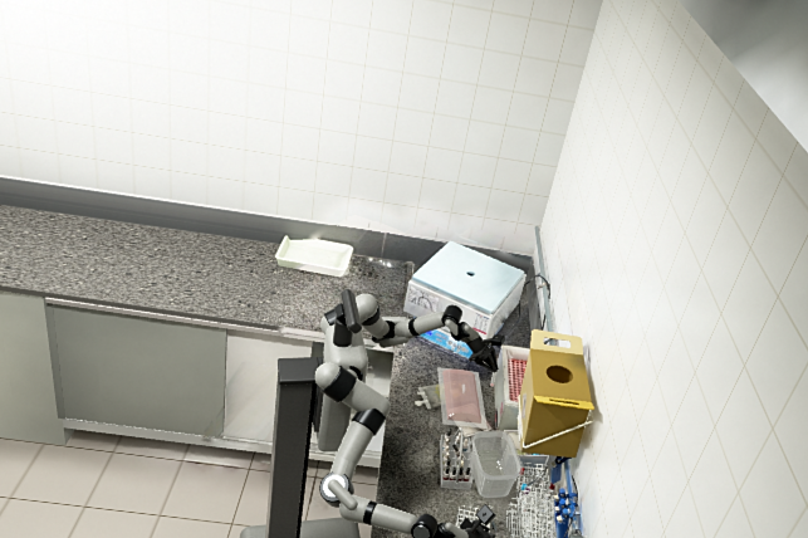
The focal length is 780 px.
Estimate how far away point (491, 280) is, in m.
3.165
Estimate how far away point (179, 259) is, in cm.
339.4
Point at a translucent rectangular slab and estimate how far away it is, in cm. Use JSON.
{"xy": [465, 410], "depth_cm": 288.5}
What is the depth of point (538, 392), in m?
2.263
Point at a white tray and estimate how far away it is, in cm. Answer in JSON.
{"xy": [307, 252], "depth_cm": 361.6}
